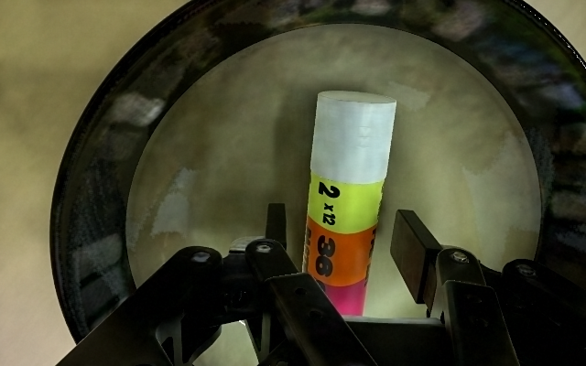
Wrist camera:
[request] Robot, how far forward along the gripper's pointing direction is the spot at pixel (x=38, y=16) from your fingertips (cm)?
[reply] 2.4 cm
[request] what sideways move puts the gripper in line with the spot at pixel (x=38, y=16) (cm)?
[reply] 12.2 cm to the left
[request] How far away is the spot at pixel (x=13, y=241) from the hand's fingertips (cm)?
[reply] 15.6 cm
[request] Where is the spot at pixel (x=20, y=183) relative to my fingertips, in my own frame (cm)?
[reply] 14.4 cm to the left, 1.3 cm up, 2.2 cm forward
[request] Up or down, in the image from the gripper's camera, to point the fingers at the spot at pixel (x=38, y=16)?
[reply] Up
